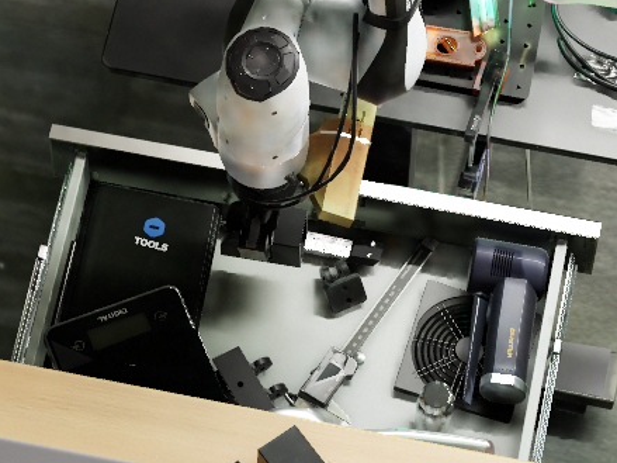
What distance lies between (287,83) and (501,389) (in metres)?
0.47

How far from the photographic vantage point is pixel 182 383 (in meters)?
3.45

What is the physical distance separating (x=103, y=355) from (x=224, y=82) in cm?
41.7

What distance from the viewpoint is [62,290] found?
3.50 metres

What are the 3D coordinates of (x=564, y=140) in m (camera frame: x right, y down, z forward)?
(0.266, -0.095, 3.588)

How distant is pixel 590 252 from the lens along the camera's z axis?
3516 millimetres

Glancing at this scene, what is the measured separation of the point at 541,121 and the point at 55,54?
113.1 cm

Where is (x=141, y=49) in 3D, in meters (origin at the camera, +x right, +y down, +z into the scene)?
(-0.177, -0.192, 3.635)

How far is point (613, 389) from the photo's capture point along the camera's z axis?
4265 millimetres

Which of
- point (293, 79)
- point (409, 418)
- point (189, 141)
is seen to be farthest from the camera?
point (189, 141)

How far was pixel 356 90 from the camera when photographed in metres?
3.19

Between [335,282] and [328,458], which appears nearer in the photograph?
[328,458]

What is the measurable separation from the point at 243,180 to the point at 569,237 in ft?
1.29

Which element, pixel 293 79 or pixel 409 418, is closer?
pixel 293 79

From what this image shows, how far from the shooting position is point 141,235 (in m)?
3.53

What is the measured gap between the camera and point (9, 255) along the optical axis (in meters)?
4.43

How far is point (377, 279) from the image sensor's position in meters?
3.54
